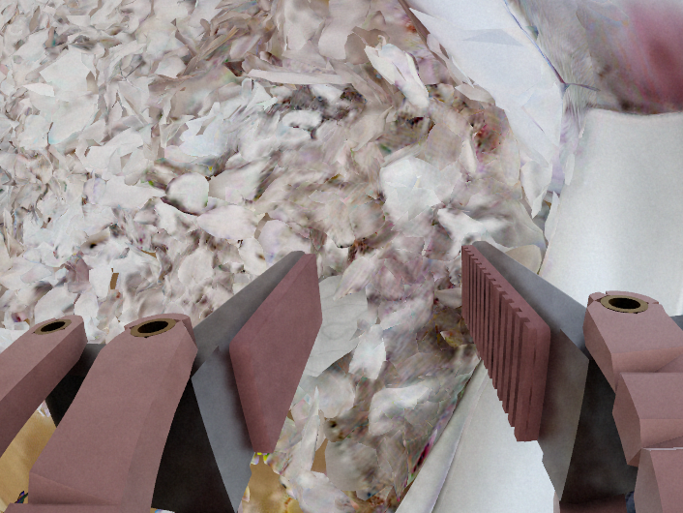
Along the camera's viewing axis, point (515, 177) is 139 mm out.
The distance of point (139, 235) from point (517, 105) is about 178 mm.
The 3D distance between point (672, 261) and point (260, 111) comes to 170 mm.
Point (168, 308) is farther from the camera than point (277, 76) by 43 mm.
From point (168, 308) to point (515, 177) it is 161 mm.
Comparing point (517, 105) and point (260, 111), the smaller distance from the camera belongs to point (517, 105).
